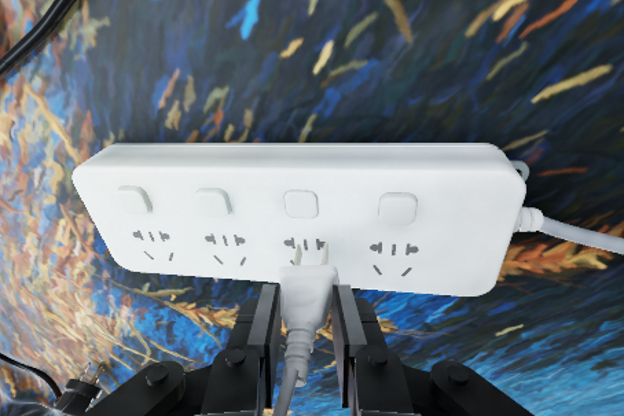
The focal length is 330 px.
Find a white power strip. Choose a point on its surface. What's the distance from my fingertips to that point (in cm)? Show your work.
Where the fingertips would meet: at (306, 316), depth ~ 12.6 cm
White power strip: at (396, 191), depth ~ 13.9 cm
Forward = object depth - fingertip depth = 13.9 - 12.6 = 1.3 cm
Right of the fingertips ~ 3.8 cm
Down from the fingertips ~ -4.7 cm
Distance = sqrt(forward**2 + right**2 + down**2) = sqrt(1.3**2 + 3.8**2 + (-4.7)**2) = 6.2 cm
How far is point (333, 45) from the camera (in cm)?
13.8
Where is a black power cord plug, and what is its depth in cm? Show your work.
Position in the image: (83, 391)
Edges: (69, 378), (97, 398)
Size in pixels = sqrt((97 - 69)**2 + (398 - 378)**2) = 34 px
Physical size ~ 3.2 cm
Depth = focal length * physical size / size in pixels = 330 * 3.2 / 34 = 31.1 cm
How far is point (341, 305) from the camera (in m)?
0.114
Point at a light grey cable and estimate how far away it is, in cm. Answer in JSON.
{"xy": [292, 376], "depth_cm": 10.3}
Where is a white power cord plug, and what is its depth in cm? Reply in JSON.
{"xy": [307, 316], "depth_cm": 12.0}
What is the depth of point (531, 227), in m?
0.152
